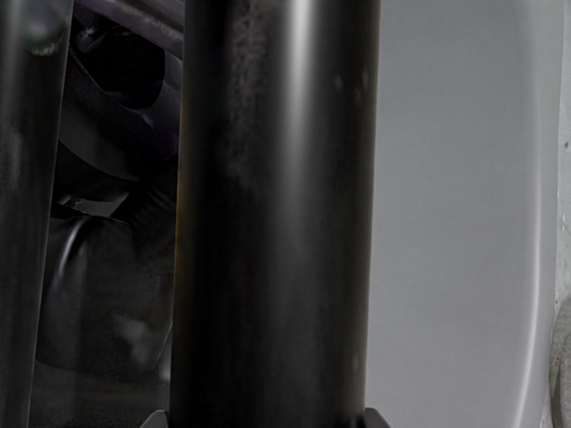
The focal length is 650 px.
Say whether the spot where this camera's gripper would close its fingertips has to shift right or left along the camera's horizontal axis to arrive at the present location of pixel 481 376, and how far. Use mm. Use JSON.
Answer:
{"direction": "right", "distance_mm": 109}

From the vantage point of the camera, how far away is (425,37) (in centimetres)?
38.6

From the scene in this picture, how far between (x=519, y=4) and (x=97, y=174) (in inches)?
9.94

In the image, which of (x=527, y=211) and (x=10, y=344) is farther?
(x=527, y=211)

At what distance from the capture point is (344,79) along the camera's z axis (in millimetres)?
99

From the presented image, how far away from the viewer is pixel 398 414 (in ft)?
1.160

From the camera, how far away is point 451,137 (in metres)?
0.390

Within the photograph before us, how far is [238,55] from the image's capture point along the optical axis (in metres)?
0.097

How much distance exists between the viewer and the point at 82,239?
26.2 centimetres

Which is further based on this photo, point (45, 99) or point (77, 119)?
point (77, 119)

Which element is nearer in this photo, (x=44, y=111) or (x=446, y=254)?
(x=44, y=111)

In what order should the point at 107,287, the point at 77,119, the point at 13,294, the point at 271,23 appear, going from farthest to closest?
the point at 107,287 > the point at 77,119 > the point at 13,294 > the point at 271,23

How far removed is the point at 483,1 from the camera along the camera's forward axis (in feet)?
1.216

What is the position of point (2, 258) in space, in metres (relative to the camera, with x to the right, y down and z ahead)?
(-0.084, 0.013, 0.194)

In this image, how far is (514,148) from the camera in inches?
14.82

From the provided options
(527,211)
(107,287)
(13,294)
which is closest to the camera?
(13,294)

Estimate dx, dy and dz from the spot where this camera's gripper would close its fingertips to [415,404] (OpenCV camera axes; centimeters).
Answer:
(7.4, 6.5, 24.3)

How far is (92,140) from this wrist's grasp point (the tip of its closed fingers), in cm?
16.5

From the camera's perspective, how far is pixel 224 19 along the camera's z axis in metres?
0.099

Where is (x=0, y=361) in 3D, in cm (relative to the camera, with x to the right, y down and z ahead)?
(-8.6, 4.4, 19.6)

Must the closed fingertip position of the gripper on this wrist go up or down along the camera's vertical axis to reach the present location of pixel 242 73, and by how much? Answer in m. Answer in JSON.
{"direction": "up", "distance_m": 0.059}

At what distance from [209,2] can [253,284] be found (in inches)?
1.73

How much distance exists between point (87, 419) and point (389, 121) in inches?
9.52

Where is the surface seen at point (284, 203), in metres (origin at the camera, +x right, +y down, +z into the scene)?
(0.000, -0.001, 0.095)

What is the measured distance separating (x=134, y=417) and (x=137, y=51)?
165 mm

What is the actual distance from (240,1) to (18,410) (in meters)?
0.159
